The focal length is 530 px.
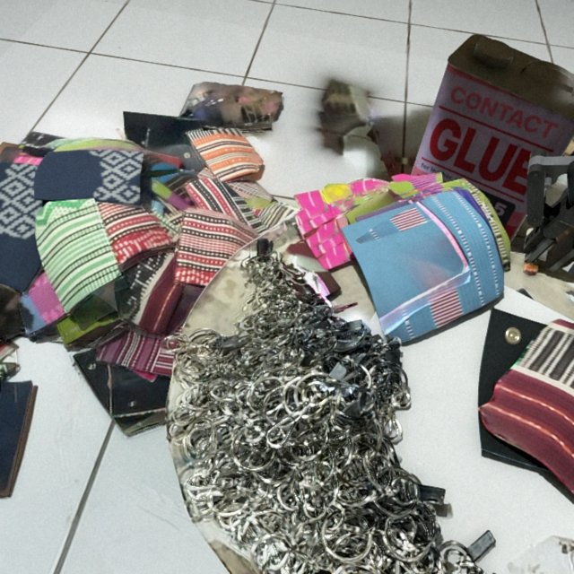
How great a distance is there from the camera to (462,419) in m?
0.386

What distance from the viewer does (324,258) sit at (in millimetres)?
469

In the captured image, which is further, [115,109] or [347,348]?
[115,109]

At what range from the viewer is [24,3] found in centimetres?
111.7

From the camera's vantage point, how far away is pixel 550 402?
367 mm

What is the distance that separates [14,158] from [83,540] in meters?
0.497

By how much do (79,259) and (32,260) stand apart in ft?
0.224

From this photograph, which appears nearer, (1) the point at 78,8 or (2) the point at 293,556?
(2) the point at 293,556

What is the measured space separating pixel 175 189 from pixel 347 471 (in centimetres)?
46.4

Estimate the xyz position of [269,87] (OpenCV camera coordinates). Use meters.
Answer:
(-0.033, -0.372, 0.993)

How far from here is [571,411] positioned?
36.1cm

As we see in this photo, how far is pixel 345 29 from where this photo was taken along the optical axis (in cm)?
114.4

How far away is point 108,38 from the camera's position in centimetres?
105.7

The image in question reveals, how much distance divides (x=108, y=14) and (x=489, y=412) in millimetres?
1112

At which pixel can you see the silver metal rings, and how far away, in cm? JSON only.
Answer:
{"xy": [293, 414], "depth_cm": 32.8}

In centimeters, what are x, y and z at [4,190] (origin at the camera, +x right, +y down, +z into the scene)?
(-34.5, -11.8, 65.0)

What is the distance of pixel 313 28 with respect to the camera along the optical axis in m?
1.137

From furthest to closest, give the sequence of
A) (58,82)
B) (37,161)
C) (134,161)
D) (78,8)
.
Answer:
1. (78,8)
2. (58,82)
3. (37,161)
4. (134,161)
